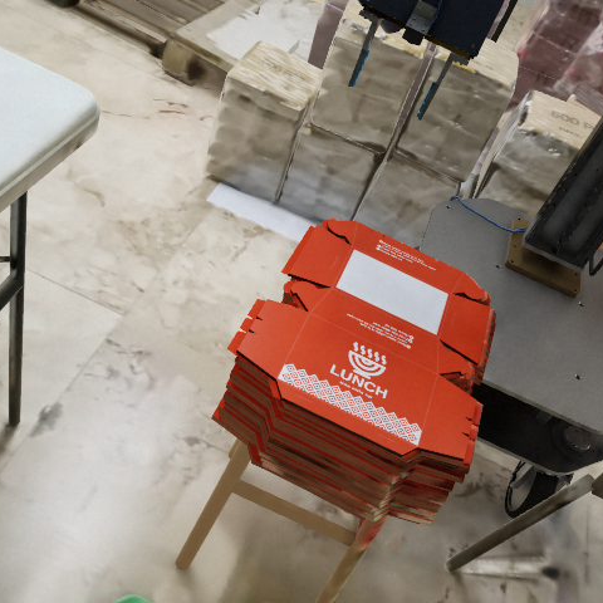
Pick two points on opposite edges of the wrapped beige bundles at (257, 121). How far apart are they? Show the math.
Actual size ≈ 40.6 cm
Endpoints: (232, 187), (285, 51)
Size in the image = √((285 − 232)² + (187 − 51)²) = 146 px
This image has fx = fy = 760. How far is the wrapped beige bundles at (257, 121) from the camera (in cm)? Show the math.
Depth = focal length × actual size / size in the image = 760 × 40.6 / 146 = 211.3 cm
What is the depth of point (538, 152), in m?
1.850
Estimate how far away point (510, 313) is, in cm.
151.1
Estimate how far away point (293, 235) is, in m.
2.132
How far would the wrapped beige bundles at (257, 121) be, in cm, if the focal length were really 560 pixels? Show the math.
Depth = focal length × actual size / size in the image = 560 × 40.6 / 146 = 155.7 cm
